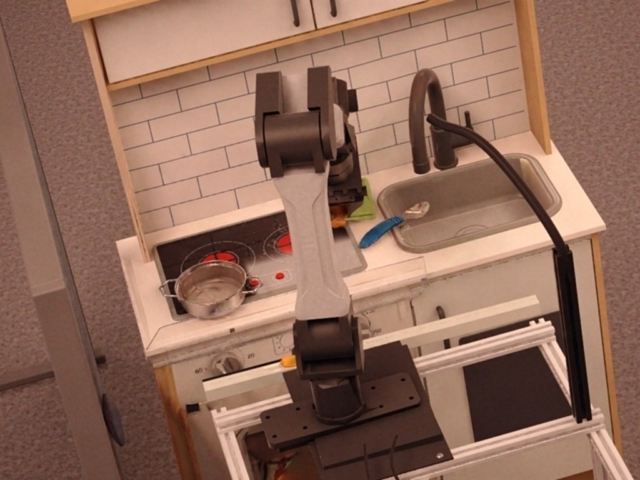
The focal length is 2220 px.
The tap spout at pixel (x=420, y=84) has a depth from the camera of 3.11 metres.
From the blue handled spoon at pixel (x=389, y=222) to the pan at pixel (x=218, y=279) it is 0.26 metres.
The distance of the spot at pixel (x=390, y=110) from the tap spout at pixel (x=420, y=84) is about 0.14 metres.
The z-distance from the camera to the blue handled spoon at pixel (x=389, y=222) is 3.14 metres.
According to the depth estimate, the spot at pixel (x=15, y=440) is 3.94 metres from the camera.
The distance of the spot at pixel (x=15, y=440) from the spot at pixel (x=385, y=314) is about 1.09 metres.
